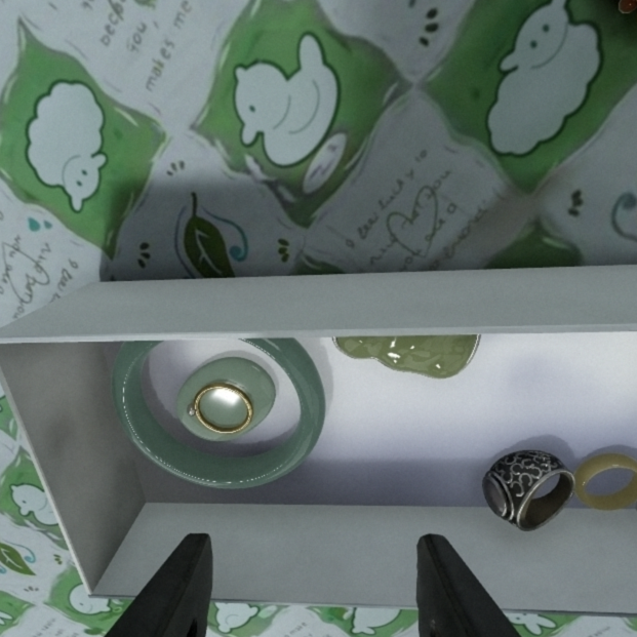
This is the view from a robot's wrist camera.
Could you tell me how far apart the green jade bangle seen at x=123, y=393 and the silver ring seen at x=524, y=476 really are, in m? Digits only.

0.133

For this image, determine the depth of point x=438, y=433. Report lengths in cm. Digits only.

15.3

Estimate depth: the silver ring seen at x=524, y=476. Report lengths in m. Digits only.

0.145

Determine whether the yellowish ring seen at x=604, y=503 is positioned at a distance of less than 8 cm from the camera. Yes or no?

no

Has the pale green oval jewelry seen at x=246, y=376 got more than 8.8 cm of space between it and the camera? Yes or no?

yes

